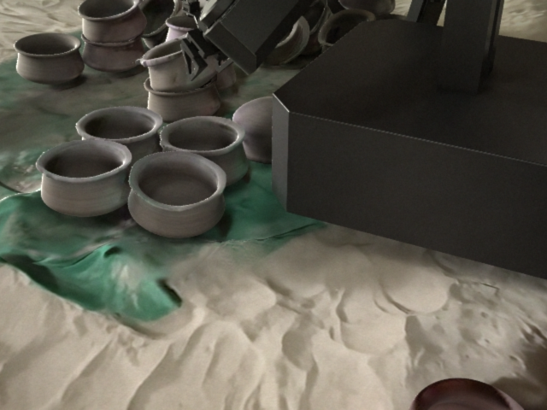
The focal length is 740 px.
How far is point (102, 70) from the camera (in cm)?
208.9
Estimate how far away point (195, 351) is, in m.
1.165
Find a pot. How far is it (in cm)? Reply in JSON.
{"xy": [50, 52], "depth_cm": 212.4}
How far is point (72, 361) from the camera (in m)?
1.132
